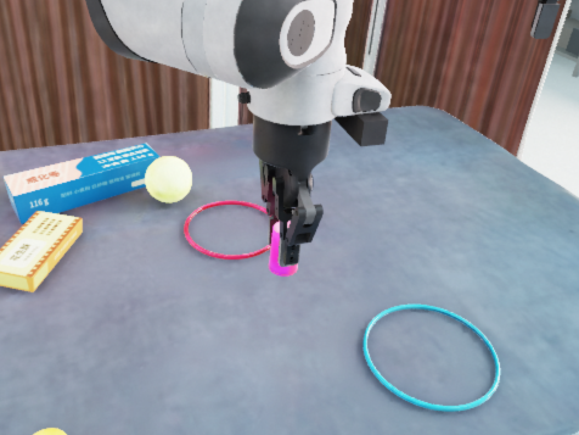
Q1. How much farther off is the point at column 52, row 143 than the pink cup at column 280, row 272? I need it in mm. Spell it out.
A1. six hundred fifty-seven millimetres

Q2. closer one? the yellow ball at column 159, row 179 / the teal ring at column 403, row 306
A2. the teal ring

Q3. Estimate the true distance between the teal ring at column 403, row 306 and the yellow ball at column 159, row 179. I need it in mm. Spell it out.
A3. three hundred sixty-three millimetres

